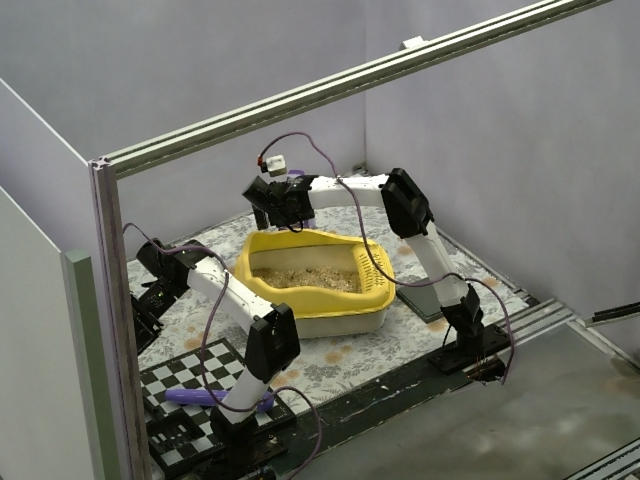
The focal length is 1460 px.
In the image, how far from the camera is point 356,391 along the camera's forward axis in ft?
10.556

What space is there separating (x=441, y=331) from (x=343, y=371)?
26.6cm

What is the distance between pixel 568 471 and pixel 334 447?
488 mm

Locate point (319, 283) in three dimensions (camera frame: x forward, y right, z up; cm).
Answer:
(352.9, -0.1, -10.5)

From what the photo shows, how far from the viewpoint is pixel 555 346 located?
10.939 ft

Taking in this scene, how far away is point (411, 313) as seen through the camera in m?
3.433

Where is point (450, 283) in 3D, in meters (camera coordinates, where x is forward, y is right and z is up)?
(3.193, 0.286, -0.095)

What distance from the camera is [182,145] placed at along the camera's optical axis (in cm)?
216.9

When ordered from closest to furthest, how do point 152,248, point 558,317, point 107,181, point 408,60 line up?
point 107,181, point 408,60, point 152,248, point 558,317

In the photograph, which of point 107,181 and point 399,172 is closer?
point 107,181

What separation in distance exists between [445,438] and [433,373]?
0.206 meters

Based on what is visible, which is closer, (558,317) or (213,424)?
(213,424)

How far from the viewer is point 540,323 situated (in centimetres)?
340.2

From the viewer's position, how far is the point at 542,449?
3.062 metres

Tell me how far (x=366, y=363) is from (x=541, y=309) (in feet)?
1.533

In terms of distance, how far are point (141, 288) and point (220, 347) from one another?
1.073 feet

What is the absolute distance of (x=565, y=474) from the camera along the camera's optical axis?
3001 mm

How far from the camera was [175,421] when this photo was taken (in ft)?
10.167

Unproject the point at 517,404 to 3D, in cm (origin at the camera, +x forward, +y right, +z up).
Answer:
(317.7, 43.0, -35.8)

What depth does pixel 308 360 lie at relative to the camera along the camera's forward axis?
3.301 m

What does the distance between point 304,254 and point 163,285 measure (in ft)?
2.331

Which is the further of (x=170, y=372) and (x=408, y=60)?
(x=170, y=372)

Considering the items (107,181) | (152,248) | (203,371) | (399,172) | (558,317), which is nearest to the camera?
(107,181)
